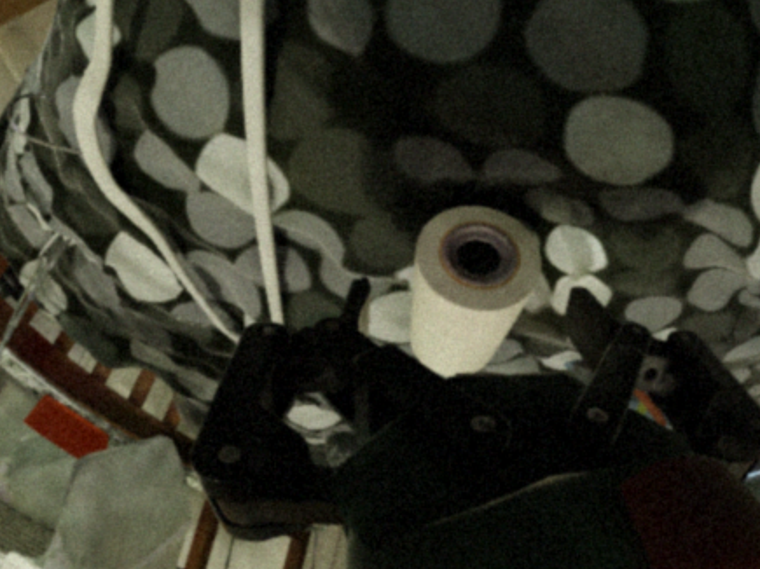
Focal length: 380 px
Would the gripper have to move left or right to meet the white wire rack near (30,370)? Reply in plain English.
With the gripper as reference, the white wire rack near (30,370) sits to the left.
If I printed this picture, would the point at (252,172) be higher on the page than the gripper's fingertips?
Yes.
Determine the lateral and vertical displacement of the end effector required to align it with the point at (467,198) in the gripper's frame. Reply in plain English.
Aligning the claw with the point at (467,198) in the end effector's frame takes 0.2 inches to the right and 1.3 inches up.
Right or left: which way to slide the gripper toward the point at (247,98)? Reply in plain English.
The point at (247,98) is positioned to the gripper's left.
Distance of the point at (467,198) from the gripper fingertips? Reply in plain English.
The point at (467,198) sits 2.3 inches from the gripper's fingertips.
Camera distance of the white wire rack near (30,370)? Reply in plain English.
The z-distance from the camera to the white wire rack near (30,370) is 8.6 inches.
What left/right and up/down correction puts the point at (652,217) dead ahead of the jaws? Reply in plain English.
The in-plane displacement between the gripper axis and the point at (652,217) amounts to 3.8 inches to the right and 1.3 inches up.
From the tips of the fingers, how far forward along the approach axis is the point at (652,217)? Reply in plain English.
The remaining forward travel before the fingers are even with the point at (652,217) is 0.3 inches.
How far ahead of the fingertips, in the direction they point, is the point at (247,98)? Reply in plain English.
The approach-axis offset between the TCP and the point at (247,98) is 0.2 inches.
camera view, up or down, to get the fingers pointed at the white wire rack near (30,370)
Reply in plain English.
Aiming the end effector at the white wire rack near (30,370) requires, in the camera image, a move down.
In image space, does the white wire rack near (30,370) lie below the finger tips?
Yes.
